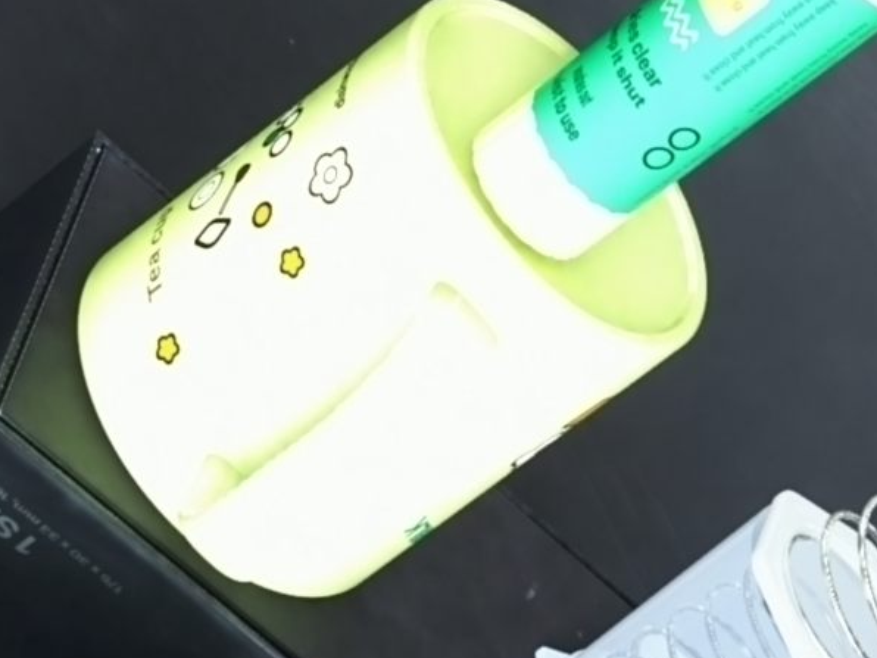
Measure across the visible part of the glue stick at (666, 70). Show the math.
Physical span: about 3.0 cm
Edges: (625, 17), (723, 145)
Span in pixels = sqrt((723 - 625)^2 + (145 - 17)^2) = 161 px
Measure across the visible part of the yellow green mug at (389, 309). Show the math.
Physical span: about 8.2 cm
Edges: (257, 135), (511, 470)
Span in pixels = sqrt((511 - 257)^2 + (470 - 135)^2) = 420 px
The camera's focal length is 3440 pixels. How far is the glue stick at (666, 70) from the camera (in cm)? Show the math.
Depth = focal length * physical span / span in pixels = 3440 * 3.0 / 161 = 64.1 cm
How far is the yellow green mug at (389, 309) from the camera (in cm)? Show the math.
Depth = focal length * physical span / span in pixels = 3440 * 8.2 / 420 = 67.2 cm
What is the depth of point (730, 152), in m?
1.154
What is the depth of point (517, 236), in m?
0.646
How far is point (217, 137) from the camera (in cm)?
91.2
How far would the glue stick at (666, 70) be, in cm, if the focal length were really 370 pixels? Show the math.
Depth = focal length * physical span / span in pixels = 370 * 3.0 / 161 = 6.9 cm
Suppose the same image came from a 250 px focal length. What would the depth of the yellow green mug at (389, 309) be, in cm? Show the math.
Depth = focal length * physical span / span in pixels = 250 * 8.2 / 420 = 4.9 cm
